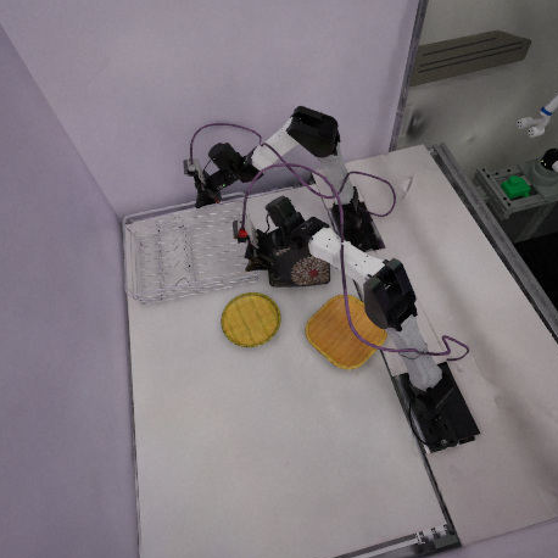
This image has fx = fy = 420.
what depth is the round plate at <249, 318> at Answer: Around 49.7 inches.
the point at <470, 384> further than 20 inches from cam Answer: yes
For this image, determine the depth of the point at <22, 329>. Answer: It's 28.6 inches away.
